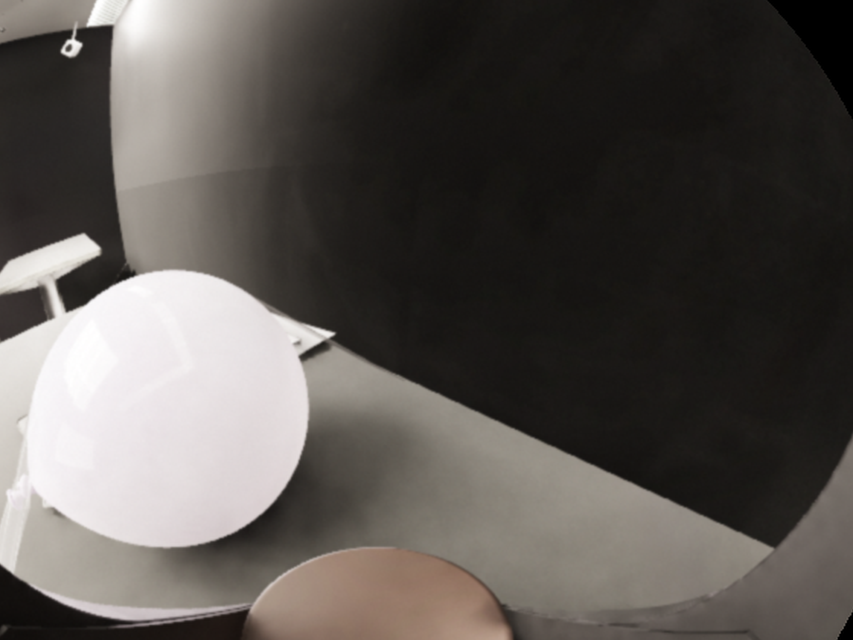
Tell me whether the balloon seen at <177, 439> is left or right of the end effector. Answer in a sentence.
In the photo, the balloon seen at <177, 439> is found to the left of the gripper.
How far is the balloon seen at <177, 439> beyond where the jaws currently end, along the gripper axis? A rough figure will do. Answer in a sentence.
The fingertips would draw level with the balloon seen at <177, 439> after a forward move of 2 inches.
